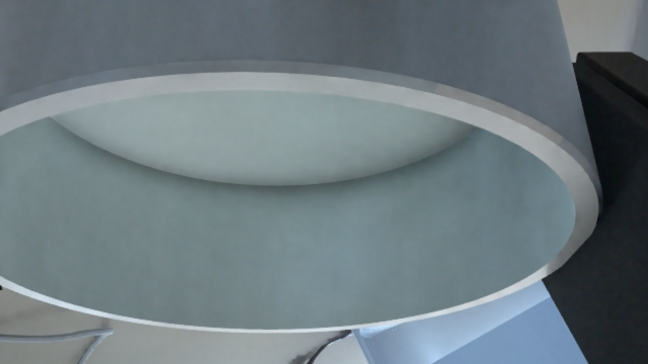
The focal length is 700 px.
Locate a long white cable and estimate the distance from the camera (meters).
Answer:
(61, 338), 0.330 meters

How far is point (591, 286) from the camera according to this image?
0.07 m

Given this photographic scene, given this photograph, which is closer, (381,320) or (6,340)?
(381,320)

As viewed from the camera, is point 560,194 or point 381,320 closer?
point 560,194

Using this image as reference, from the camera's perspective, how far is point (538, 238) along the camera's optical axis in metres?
0.08

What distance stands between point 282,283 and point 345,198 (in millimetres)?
17

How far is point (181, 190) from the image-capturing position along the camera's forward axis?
11.0cm

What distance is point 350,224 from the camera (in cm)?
11.0

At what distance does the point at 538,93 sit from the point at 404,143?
4.9cm

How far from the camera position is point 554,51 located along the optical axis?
6.1 centimetres

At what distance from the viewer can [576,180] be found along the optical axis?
0.06m

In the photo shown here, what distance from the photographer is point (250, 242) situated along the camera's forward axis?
111mm

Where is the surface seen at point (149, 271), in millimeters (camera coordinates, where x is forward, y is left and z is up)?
(102, 25, -13)

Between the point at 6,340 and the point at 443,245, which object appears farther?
the point at 6,340

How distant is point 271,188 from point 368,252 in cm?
2.0

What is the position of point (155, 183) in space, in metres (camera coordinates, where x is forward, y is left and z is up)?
(0.108, 0.026, 0.000)

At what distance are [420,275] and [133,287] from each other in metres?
0.04

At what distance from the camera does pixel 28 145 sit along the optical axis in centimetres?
9.0
